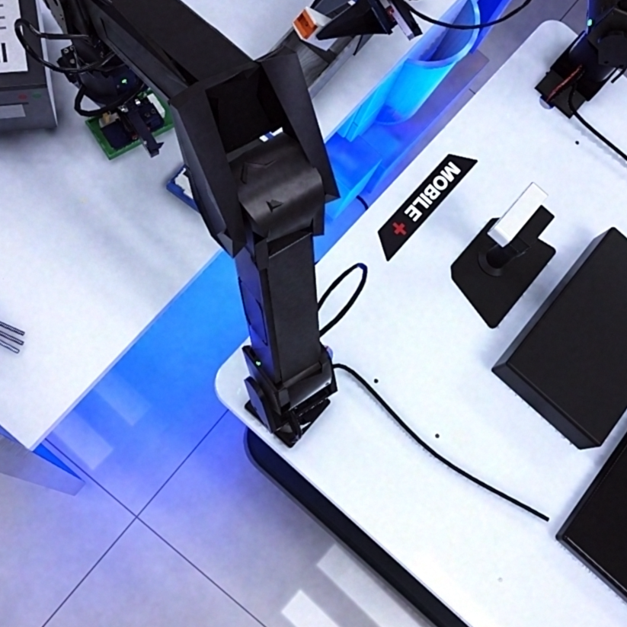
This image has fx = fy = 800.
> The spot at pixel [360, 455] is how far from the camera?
87.4 cm
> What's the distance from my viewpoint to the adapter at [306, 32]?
87.7 cm
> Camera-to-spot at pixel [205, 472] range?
154.7 cm
